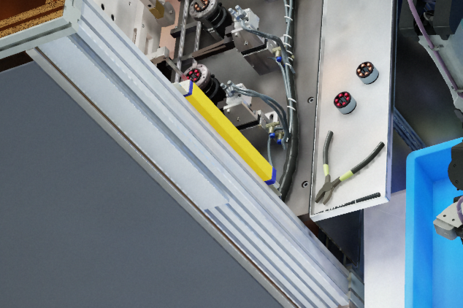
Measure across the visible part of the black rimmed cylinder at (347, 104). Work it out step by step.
Physical size ≈ 4.3 cm
Edge pixels: (337, 94), (353, 110)
Size in the image = √((353 - 337)² + (110 - 94)²) = 23 px
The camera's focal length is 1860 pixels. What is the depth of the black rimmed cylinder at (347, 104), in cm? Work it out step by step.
Depth = focal length · physical size / size in the image = 1860 · 4.3 / 23 = 347.7 cm
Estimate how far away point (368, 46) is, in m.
3.473
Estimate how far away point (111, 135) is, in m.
2.989
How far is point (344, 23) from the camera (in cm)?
354.4
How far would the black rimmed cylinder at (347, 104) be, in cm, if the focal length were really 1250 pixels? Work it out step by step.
Depth = focal length · physical size / size in the image = 1250 · 4.3 / 23 = 233.7 cm
